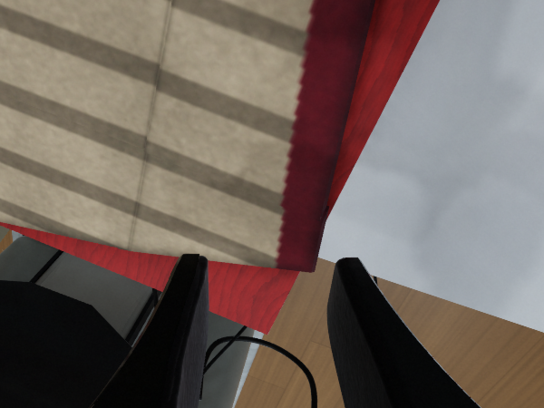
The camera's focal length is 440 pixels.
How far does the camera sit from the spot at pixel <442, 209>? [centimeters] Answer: Roughly 26.1 cm from the viewpoint.
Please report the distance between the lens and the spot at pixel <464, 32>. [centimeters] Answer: Somewhere near 20.8 cm.
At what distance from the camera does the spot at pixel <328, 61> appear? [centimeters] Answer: 12.1 cm, roughly.
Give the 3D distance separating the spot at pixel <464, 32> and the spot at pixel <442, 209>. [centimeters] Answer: It's about 9.8 cm.
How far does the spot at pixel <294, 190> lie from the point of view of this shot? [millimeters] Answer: I'd estimate 146 mm.
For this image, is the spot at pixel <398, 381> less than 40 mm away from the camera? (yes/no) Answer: no
